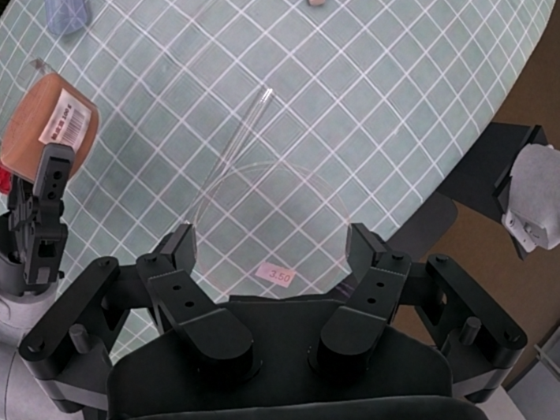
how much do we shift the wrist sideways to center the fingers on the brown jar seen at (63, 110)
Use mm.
left 130

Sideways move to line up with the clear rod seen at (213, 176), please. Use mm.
left 60

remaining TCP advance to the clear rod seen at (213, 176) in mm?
164

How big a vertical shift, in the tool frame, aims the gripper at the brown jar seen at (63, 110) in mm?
up 74

